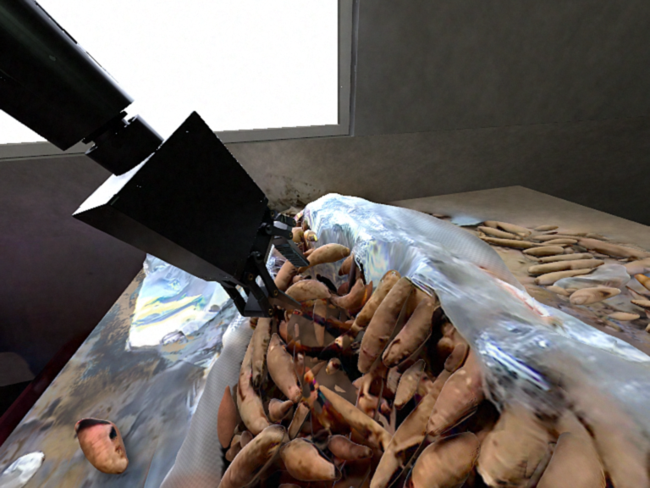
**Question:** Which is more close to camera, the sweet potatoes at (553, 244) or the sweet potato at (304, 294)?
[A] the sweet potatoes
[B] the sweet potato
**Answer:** B

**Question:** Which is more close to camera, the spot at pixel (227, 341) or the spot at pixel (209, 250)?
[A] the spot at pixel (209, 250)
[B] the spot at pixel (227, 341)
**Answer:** A

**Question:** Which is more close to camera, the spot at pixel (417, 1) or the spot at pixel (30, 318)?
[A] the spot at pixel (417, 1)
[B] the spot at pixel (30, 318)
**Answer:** A

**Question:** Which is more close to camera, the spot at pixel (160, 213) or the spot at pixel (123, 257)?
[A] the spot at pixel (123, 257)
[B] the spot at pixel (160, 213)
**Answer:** B

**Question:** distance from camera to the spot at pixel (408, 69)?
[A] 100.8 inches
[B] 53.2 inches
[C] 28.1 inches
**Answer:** C

